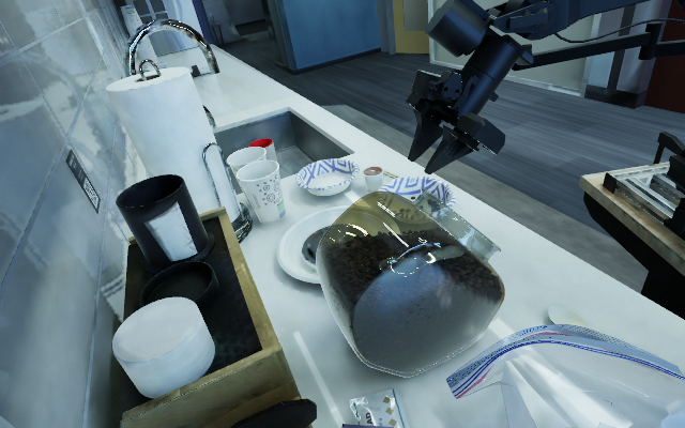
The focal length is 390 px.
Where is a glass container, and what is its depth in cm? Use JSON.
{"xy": [375, 279], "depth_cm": 39.1}
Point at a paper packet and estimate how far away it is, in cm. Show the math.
Pixel: (387, 410)
Opposite edges: (353, 420), (403, 407)
Apparent span = √((403 − 353)² + (420 − 407)²) = 52 px
Real span ≈ 5.9 cm
Depth = focal length × real span / apparent span = 390 × 5.9 / 52 = 44.2 cm
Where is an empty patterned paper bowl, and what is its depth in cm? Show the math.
Pixel: (317, 182)
Opposite edges: (295, 177), (355, 177)
Apparent span = 355 − 295 = 60 px
Real span ≈ 14.4 cm
Depth = focal length × real span / apparent span = 390 × 14.4 / 60 = 93.6 cm
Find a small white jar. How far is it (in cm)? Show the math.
Pixel: (173, 329)
Opposite edges: (144, 306), (180, 386)
Apparent span = √((180 − 144)² + (386 − 306)²) = 88 px
Real span ≈ 7.0 cm
Depth = focal length × real span / apparent span = 390 × 7.0 / 88 = 31.0 cm
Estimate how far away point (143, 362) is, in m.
0.26
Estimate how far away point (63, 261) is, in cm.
33.9
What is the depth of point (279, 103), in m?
1.54
